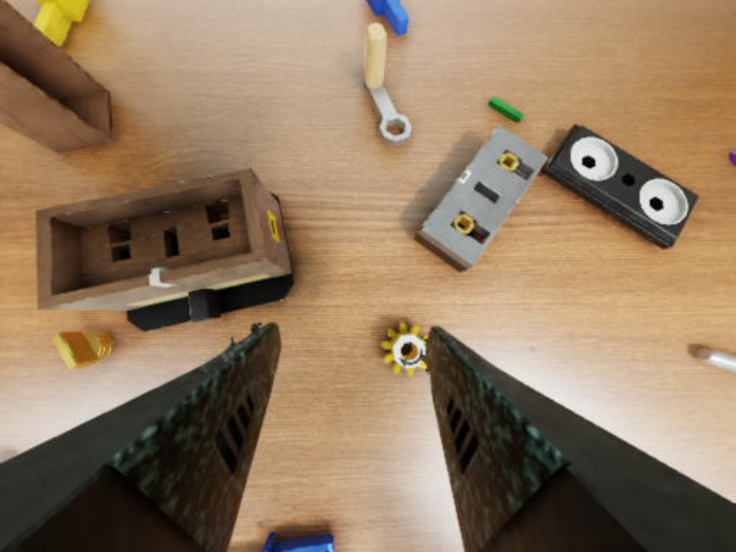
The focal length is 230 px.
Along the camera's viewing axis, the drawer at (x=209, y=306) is 17.4 centimetres out.
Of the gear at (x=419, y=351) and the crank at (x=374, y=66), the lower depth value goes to the gear.
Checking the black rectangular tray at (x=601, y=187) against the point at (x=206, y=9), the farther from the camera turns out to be the point at (x=206, y=9).
